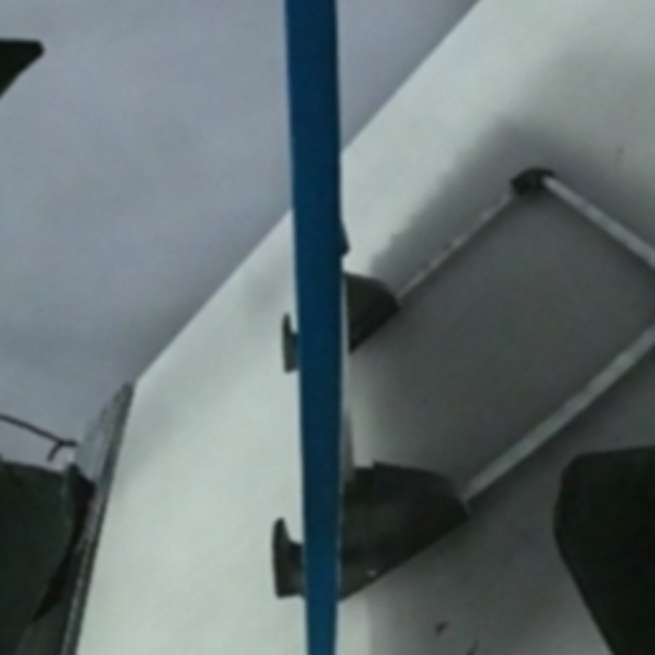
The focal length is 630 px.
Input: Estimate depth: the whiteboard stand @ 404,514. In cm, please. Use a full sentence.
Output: The distance between the lens and the whiteboard stand @ 404,514 is 19.1 cm.
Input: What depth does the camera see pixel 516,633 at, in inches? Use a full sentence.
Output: Pixel 516,633 is at a depth of 5.9 in.
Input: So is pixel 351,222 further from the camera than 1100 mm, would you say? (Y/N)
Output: N
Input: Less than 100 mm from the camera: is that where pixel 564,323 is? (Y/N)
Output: N
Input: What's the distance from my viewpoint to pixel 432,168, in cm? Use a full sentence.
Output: The range from the camera to pixel 432,168 is 43.4 cm.
